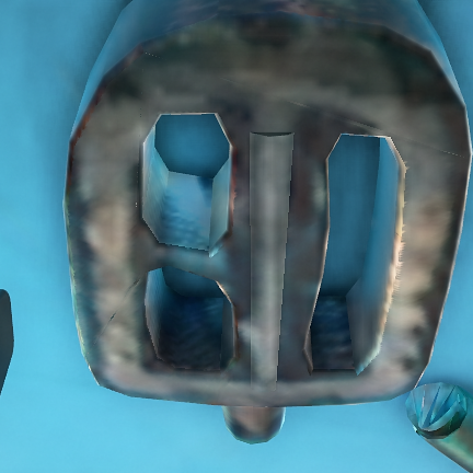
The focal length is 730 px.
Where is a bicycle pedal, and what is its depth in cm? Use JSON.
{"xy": [290, 87], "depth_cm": 9.5}
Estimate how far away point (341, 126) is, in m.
0.099
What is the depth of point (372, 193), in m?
0.133
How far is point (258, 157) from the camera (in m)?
0.102
